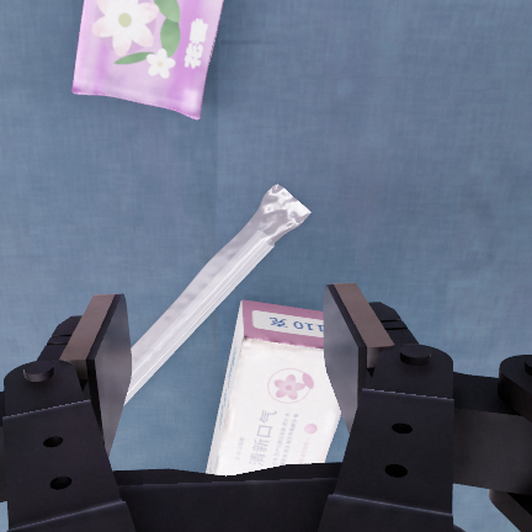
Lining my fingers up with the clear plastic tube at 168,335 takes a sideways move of 29 mm to the left.
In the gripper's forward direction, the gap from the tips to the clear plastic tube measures 199 mm.
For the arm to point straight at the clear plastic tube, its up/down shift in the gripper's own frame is 90 mm down.
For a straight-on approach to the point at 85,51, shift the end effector 57 mm to the left and 61 mm up.
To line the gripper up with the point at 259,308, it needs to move 21 mm to the right.
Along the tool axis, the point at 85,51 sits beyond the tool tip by 147 mm.
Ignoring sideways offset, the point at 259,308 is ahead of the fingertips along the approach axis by 199 mm.
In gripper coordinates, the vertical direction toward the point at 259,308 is down.
